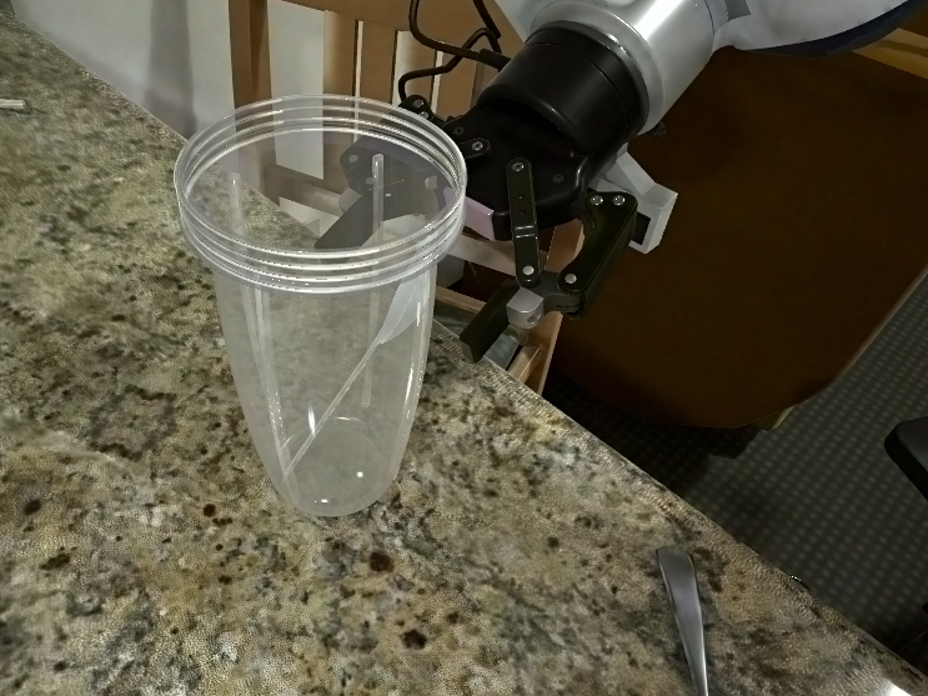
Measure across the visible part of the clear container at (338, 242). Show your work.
Actual size ~ 15.9 cm
Opposite edges: (288, 96), (407, 442)
Size in the image = sqrt((407 - 288)**2 + (442 - 96)**2) = 366 px
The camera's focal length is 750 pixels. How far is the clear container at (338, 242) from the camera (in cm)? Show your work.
Distance from the camera = focal length * actual size / size in the image = 750 * 15.9 / 366 = 32.6 cm
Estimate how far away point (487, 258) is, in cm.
96.7
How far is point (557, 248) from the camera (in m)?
0.897
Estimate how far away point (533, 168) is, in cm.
36.7
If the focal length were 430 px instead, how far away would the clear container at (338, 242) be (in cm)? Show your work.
Distance from the camera = focal length * actual size / size in the image = 430 * 15.9 / 366 = 18.7 cm
